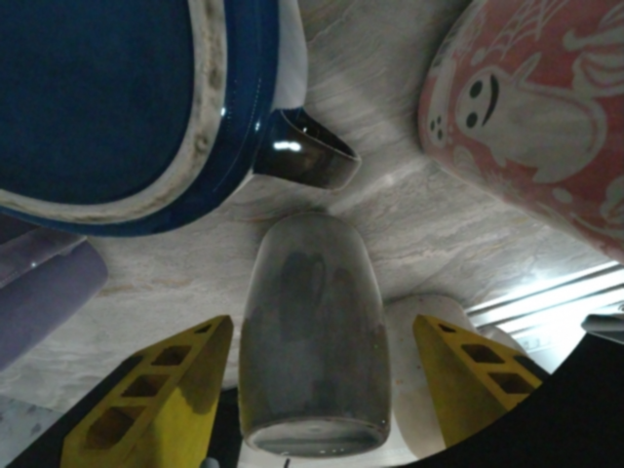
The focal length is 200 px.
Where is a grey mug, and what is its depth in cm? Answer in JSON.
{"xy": [321, 402], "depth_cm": 6.1}
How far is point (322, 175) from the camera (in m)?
0.063
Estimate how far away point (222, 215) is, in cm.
13.9
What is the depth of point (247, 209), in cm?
13.6
